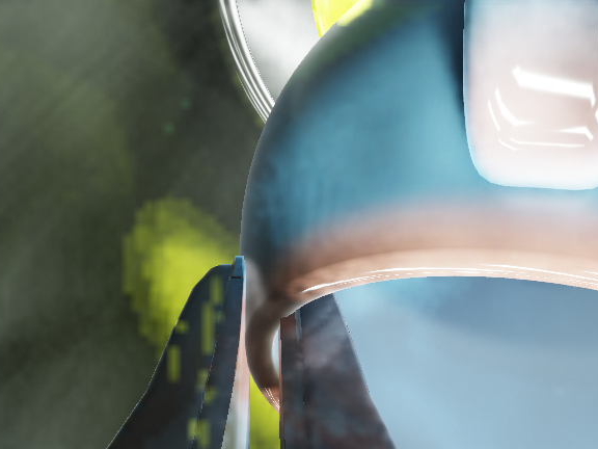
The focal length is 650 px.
spatial distance the point at (145,328) to the point at (147,410) (millimeters) = 122
sensor-to-point at (89,79) distance (millimeters) = 150
the point at (549,71) camera range (millimeters) = 44
